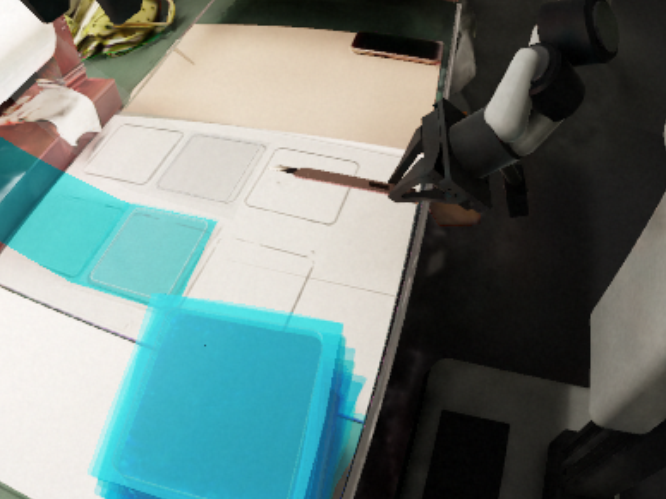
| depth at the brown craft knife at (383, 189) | 54.3cm. |
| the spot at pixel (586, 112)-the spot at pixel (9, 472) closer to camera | The spot at pixel (9, 472). |
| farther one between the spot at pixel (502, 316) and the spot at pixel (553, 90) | The spot at pixel (502, 316). |
